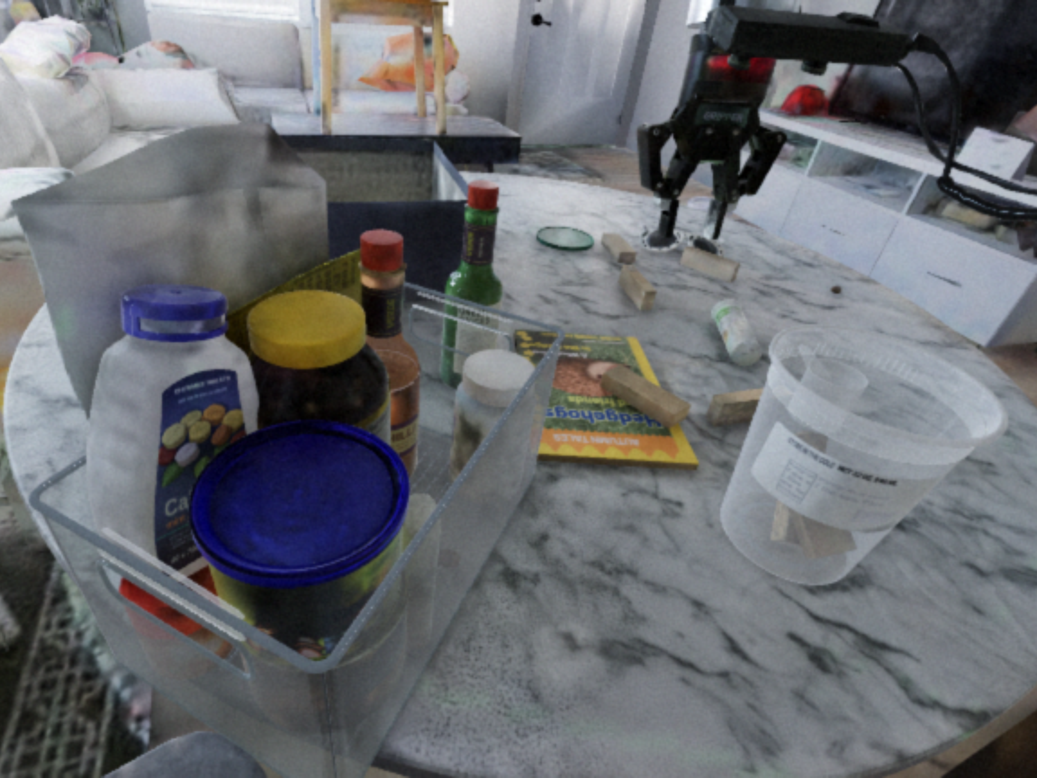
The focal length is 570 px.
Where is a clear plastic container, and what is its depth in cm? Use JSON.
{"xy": [847, 487], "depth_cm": 31.0}
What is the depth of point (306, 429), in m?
0.26
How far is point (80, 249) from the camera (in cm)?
22.3
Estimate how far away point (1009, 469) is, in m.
0.48
